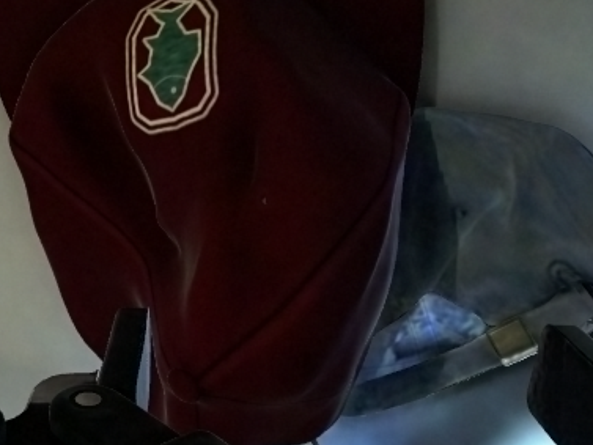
alignment offset from the tool axis to point (504,63) - Right by 9.2 cm, up by 4.8 cm.
pre-approach fingertip alignment for point (494,423) - Right by 12.5 cm, down by 13.9 cm.
point (494,423) approach depth from the jaw tips - 17.1 cm.
camera range to point (504,63) - 29.3 cm.
